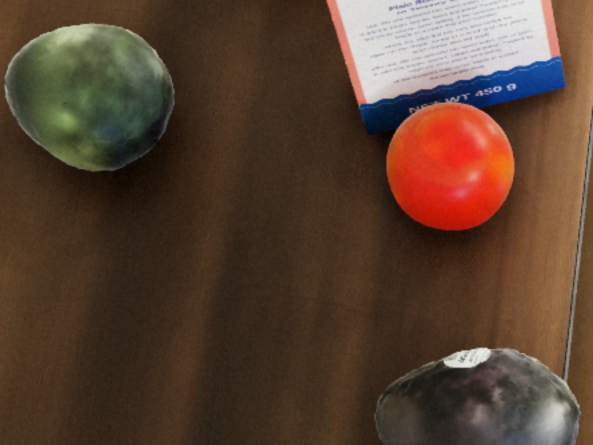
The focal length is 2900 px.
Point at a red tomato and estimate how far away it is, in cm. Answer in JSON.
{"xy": [468, 161], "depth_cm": 127.3}
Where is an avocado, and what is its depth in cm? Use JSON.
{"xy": [507, 423], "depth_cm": 119.9}
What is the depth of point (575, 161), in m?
1.32
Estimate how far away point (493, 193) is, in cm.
128.2
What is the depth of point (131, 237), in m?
1.33
